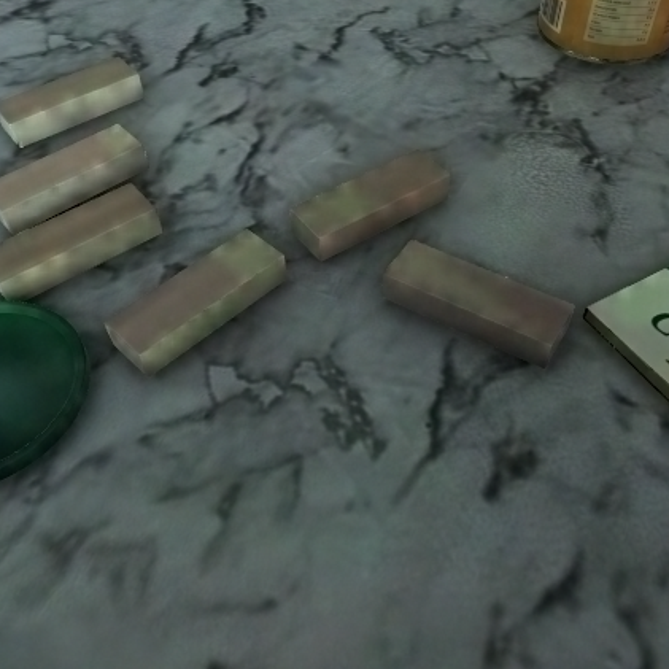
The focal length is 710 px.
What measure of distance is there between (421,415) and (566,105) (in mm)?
224

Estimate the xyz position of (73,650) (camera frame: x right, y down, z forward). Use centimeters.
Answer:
(-8.0, 9.7, 21.9)

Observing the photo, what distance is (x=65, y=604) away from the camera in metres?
0.228

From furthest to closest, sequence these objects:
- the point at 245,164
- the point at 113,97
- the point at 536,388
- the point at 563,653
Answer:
1. the point at 113,97
2. the point at 245,164
3. the point at 536,388
4. the point at 563,653

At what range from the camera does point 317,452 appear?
25.9 cm

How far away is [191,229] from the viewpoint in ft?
1.109

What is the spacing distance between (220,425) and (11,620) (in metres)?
0.092

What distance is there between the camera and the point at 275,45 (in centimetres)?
44.3

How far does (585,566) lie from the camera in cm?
22.8

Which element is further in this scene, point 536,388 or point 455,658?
point 536,388

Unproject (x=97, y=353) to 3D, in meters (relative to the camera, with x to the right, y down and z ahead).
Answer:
(-0.097, 0.008, 0.292)

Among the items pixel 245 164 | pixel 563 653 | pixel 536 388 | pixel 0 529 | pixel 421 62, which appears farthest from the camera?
pixel 421 62

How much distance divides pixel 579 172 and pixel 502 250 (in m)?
0.072

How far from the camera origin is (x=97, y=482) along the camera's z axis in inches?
10.04

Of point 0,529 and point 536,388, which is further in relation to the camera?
point 536,388

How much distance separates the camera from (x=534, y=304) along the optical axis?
0.280 metres

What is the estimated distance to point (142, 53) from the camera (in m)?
0.442

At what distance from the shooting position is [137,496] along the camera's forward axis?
251mm

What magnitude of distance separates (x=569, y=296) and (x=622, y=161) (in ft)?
0.338

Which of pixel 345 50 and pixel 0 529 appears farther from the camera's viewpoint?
pixel 345 50

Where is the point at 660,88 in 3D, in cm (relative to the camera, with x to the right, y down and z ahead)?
(18.6, -14.1, 40.0)

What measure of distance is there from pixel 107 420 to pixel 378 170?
167 mm

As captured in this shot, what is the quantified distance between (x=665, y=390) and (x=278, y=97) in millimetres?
263
